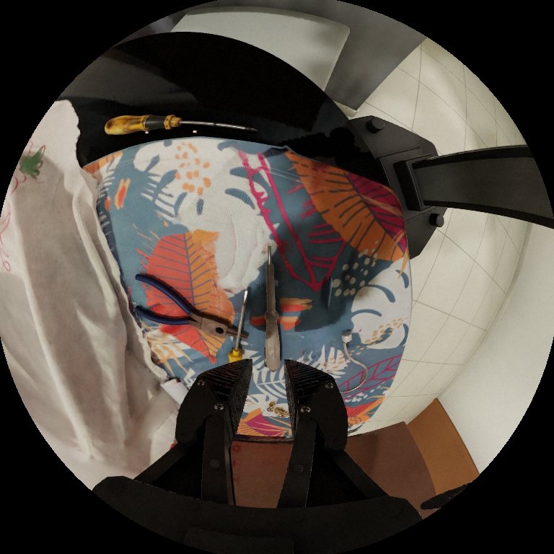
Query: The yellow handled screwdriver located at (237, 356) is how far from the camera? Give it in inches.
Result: 7.4 inches.
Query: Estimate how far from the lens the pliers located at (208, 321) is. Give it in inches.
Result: 7.0 inches.
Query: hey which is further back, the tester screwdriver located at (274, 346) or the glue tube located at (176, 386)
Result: The glue tube.
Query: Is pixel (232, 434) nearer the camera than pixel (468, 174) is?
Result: Yes.
